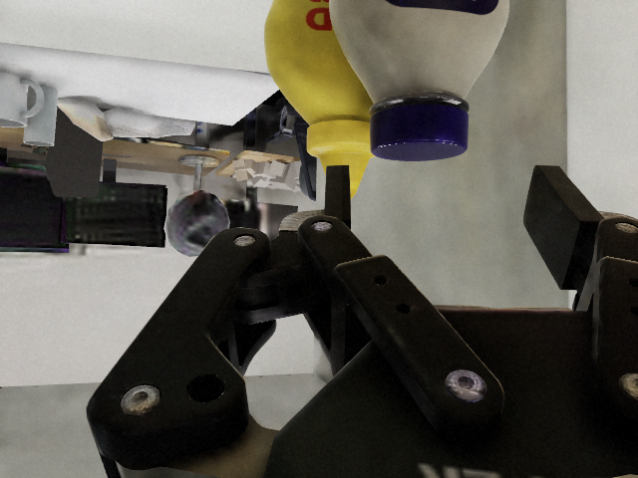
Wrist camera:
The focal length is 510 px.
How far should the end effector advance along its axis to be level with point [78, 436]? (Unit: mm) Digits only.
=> 63
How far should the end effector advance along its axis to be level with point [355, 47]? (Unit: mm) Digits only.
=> 57
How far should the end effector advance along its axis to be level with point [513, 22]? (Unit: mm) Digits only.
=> 104
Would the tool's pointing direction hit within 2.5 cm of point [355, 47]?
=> No
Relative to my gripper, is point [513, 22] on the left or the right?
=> right
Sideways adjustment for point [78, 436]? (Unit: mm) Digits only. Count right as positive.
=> -207
